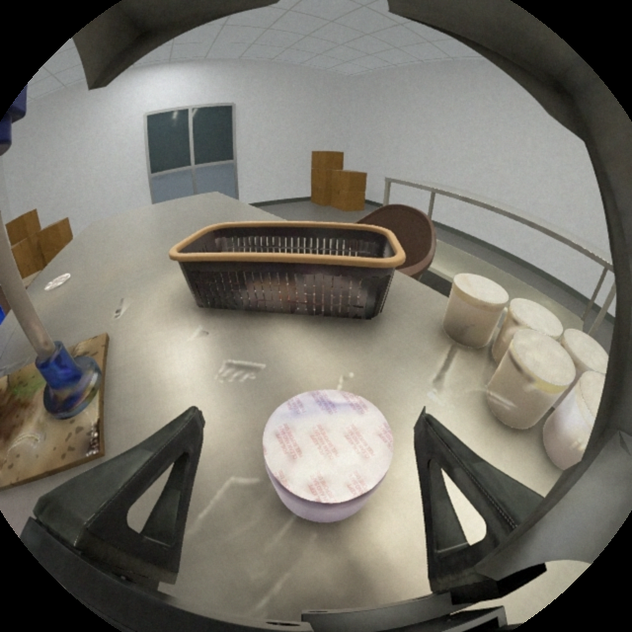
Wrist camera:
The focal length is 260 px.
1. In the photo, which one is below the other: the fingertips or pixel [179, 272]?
the fingertips
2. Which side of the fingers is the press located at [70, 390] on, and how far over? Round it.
left: 23 centimetres
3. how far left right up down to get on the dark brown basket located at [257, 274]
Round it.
left: 6 centimetres and up: 0 centimetres
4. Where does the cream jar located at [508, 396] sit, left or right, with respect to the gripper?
right
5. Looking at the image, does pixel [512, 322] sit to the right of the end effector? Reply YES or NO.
YES
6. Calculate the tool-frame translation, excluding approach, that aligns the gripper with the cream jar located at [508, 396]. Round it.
right: 15 centimetres and down: 4 centimetres
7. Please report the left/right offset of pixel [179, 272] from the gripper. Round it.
left: 24 centimetres
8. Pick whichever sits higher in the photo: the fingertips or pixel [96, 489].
the fingertips
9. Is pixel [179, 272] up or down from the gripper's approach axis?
down
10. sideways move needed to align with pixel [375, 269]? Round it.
right: 6 centimetres
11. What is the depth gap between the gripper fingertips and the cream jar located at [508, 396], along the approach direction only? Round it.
4 centimetres
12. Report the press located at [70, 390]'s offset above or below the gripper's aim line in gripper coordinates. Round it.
down: 5 centimetres
